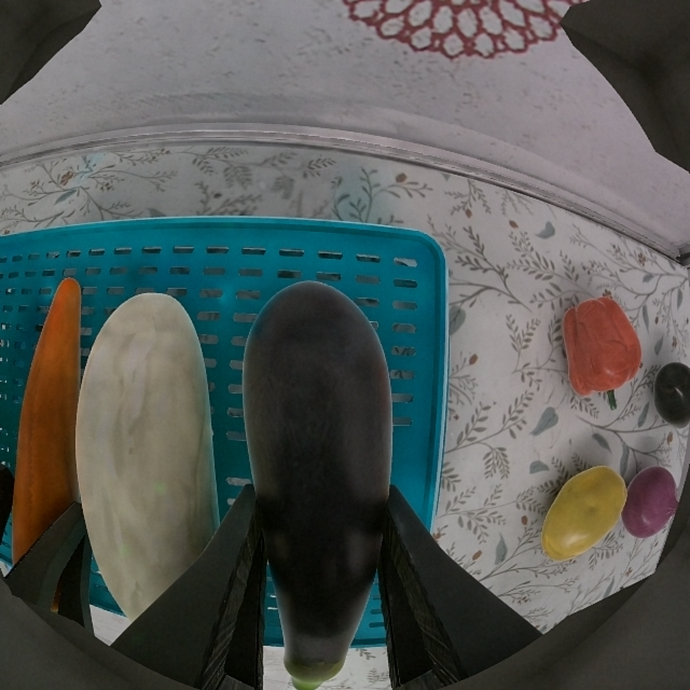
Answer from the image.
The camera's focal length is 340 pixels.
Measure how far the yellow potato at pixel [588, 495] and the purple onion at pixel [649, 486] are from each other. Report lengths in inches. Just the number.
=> 4.0
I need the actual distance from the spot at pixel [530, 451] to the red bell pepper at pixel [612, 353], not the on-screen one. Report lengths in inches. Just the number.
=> 4.1
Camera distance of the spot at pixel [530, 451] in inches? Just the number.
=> 9.5
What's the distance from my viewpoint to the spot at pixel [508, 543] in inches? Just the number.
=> 9.2
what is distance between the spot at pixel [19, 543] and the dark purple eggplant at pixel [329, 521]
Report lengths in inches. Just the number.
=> 5.0
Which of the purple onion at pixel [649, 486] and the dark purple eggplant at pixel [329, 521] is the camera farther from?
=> purple onion
